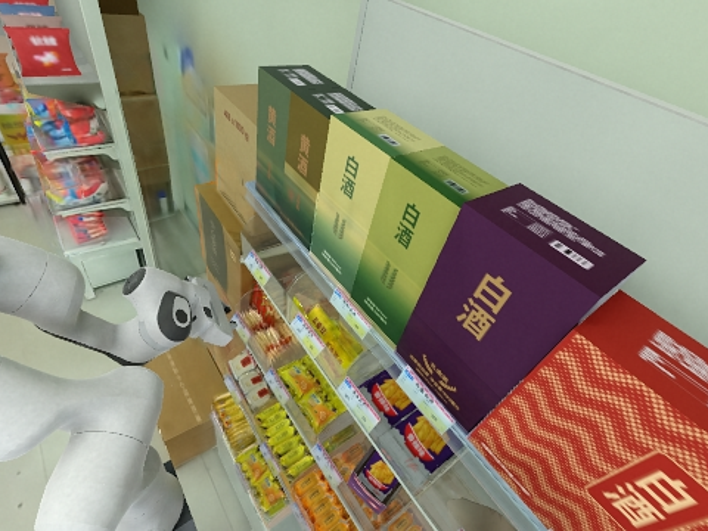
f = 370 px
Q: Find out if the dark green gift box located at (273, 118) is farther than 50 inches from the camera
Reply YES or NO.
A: NO
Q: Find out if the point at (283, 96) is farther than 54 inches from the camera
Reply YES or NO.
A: NO
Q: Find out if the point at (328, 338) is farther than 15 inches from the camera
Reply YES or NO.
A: YES
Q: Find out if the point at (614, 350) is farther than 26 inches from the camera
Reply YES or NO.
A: NO
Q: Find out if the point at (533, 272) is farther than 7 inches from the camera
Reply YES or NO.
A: YES
